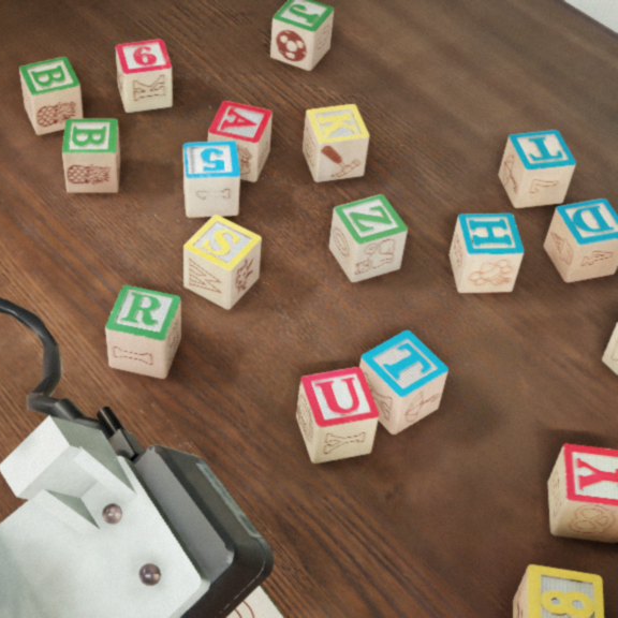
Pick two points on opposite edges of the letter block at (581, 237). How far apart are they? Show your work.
Real size ≈ 4.1 cm
Edges: (575, 202), (589, 278)
Apparent size = √((589 - 575)² + (278 - 202)²) = 77 px
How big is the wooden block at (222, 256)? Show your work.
Real size ≈ 4.1 cm
Edges: (202, 295), (239, 226)
Apparent size = √((239 - 202)² + (295 - 226)²) = 78 px
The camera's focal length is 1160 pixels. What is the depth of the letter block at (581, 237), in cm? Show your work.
Depth = focal length × real size / apparent size = 1160 × 4.1 / 77 = 61.8 cm
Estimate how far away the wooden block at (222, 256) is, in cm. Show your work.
Depth = focal length × real size / apparent size = 1160 × 4.1 / 78 = 61.0 cm
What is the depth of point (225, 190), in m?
0.635
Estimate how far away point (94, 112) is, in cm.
71.0
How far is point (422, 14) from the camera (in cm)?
77.9
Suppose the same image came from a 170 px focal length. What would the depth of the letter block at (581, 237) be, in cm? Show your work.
Depth = focal length × real size / apparent size = 170 × 4.1 / 77 = 9.1 cm
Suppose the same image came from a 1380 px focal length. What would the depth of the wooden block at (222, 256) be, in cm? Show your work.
Depth = focal length × real size / apparent size = 1380 × 4.1 / 78 = 72.5 cm
